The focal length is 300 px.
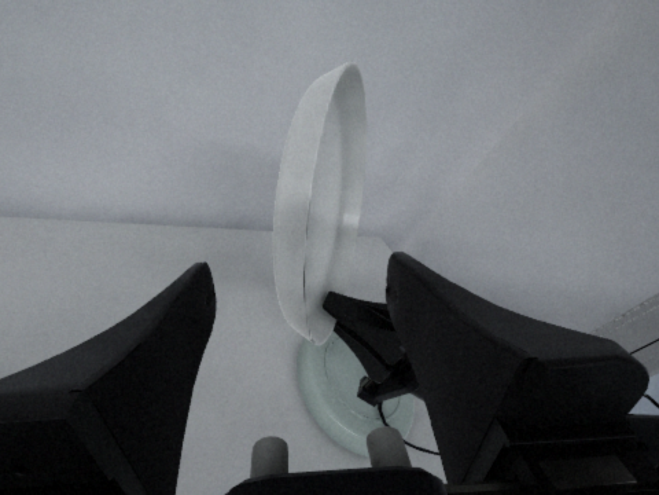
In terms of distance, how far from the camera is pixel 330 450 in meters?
0.352

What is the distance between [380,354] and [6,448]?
225mm

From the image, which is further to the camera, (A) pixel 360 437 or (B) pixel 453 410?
(A) pixel 360 437

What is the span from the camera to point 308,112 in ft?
0.465

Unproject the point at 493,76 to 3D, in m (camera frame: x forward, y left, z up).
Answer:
(0.584, -0.292, 0.310)

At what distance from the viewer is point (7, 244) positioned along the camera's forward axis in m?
0.321

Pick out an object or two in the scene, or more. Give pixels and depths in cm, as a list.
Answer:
- white round dish (337, 125): 23.9 cm

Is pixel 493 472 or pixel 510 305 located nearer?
pixel 493 472

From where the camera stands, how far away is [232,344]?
0.381m

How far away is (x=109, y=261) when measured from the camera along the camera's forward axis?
372mm

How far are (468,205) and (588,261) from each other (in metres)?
0.257

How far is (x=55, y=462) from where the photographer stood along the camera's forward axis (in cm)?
4.6

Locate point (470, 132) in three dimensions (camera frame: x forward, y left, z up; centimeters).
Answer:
(67.5, -29.1, 24.2)

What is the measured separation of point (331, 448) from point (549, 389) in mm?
365

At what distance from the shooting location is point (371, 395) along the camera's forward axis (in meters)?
0.289

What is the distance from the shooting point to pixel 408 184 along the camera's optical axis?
70.8 cm

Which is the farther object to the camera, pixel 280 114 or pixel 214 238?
pixel 214 238

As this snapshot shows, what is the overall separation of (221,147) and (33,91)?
20.3 cm
